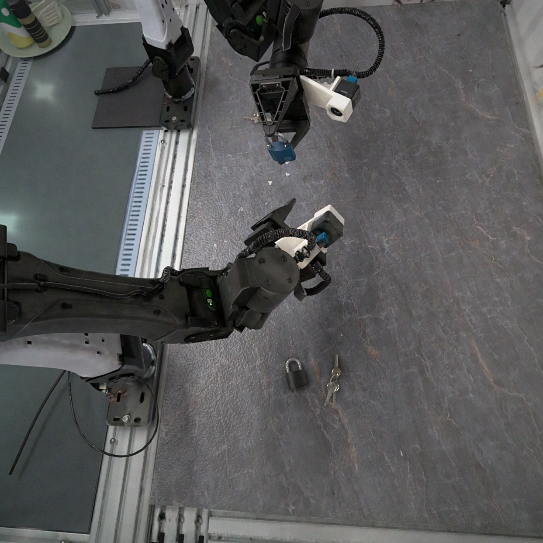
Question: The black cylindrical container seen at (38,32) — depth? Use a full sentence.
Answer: From the viewpoint of this photo, the black cylindrical container seen at (38,32) is 912 millimeters away.

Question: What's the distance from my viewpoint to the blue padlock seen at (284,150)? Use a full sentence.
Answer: In this image, the depth of the blue padlock seen at (284,150) is roughly 547 millimeters.

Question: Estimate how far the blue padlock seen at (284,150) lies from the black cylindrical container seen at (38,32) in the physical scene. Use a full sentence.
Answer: As the crow flies, the black cylindrical container seen at (38,32) to the blue padlock seen at (284,150) is 813 millimeters.

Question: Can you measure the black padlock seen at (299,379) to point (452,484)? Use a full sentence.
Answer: The real-world distance between the black padlock seen at (299,379) and point (452,484) is approximately 274 millimeters.

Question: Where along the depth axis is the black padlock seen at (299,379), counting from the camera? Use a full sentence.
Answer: The black padlock seen at (299,379) appears at a camera distance of 622 millimeters.

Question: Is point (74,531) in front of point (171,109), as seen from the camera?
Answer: Yep

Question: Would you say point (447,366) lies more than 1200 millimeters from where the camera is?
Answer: Nope

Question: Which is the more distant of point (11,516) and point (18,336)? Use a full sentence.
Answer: For point (11,516) versus point (18,336), the deeper object is point (11,516).

